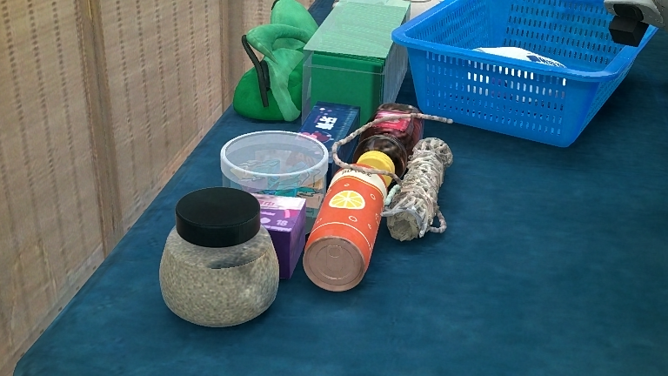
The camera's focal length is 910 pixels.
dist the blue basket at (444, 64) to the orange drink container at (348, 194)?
31.3 cm

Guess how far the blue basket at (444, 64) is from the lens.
106.5 cm

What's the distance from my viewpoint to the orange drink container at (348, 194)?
81.6 cm

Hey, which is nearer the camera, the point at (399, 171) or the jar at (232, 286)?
the jar at (232, 286)

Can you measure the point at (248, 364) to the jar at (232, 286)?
5.9 cm

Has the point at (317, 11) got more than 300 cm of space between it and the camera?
nope

